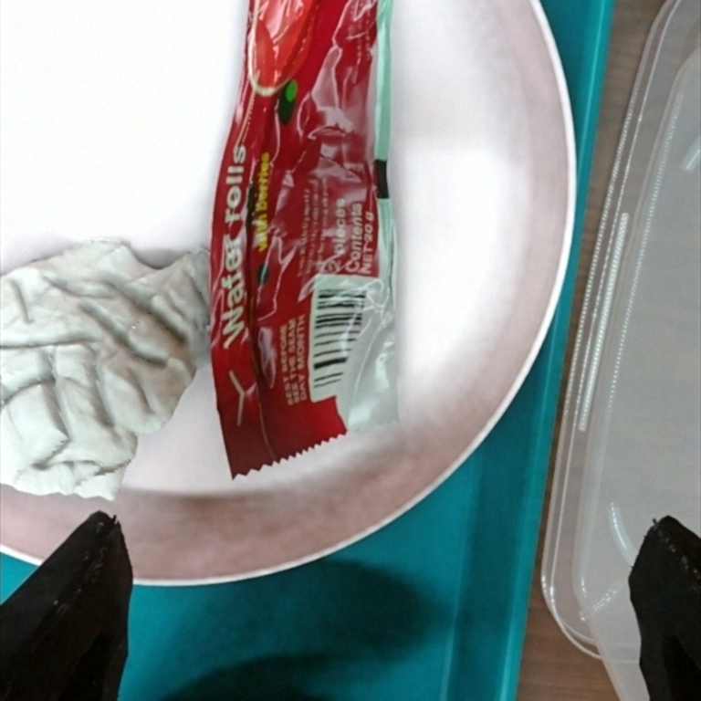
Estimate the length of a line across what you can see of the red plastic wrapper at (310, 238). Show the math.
Real span ≈ 4.3 cm
Endpoints: (210, 240), (396, 238)
Span in the image = sqrt((396 - 210)^2 + (240 - 238)^2) = 186 px
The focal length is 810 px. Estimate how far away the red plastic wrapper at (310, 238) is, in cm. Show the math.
Depth = focal length * real span / span in the image = 810 * 4.3 / 186 = 18.7 cm
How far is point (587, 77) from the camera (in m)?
0.189
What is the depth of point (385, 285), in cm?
19.6
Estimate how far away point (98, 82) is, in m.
0.191
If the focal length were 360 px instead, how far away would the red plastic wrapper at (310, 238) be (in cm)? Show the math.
Depth = focal length * real span / span in the image = 360 * 4.3 / 186 = 8.3 cm
